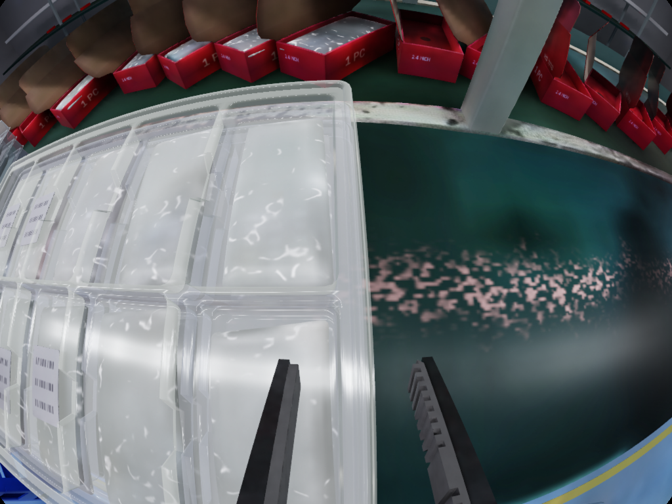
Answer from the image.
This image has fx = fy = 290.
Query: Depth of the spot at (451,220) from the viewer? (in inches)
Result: around 7.9 in
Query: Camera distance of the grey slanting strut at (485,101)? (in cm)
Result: around 20.6 cm
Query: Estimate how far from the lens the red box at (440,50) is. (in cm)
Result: around 24.2 cm
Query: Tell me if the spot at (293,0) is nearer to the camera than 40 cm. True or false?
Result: true
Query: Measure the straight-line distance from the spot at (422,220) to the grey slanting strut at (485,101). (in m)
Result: around 0.132 m
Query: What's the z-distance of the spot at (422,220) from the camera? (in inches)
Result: around 7.9 in
